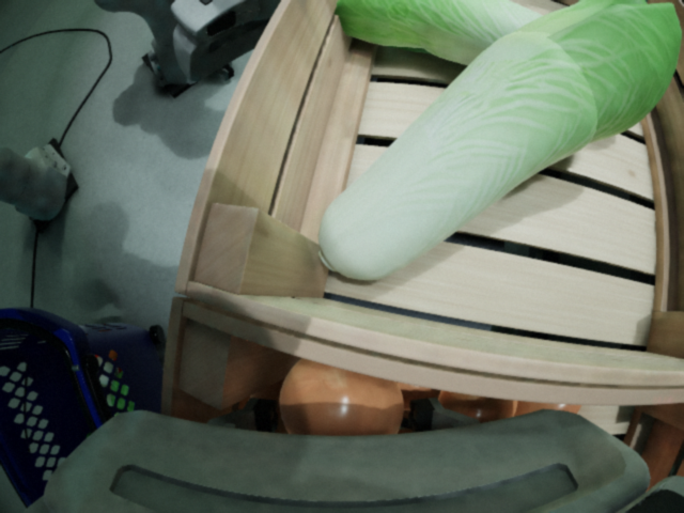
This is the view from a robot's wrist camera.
What's the camera-distance offset of the point at column 76, row 67 beyond the point at column 243, row 454? Answer in centimeters. Digits only. -> 43.0
How far back from the lens is the blue shopping basket near column 70, row 404? Answer in centimeters. Digits only. -> 37.7
Would you say the green cabbage near column 409, row 196 or the point at column 548, row 330 is farther from the camera? -> point at column 548, row 330
Figure out whether the point at column 589, row 77 or the point at column 389, row 123 is nearer the camera. -> point at column 589, row 77
i need the depth for the point at column 84, row 171
Answer in centimeters. Digits only. -> 52.3
What's the depth of the point at column 258, row 238 in this frame? Answer in centimeters. Digits only. -> 12.3
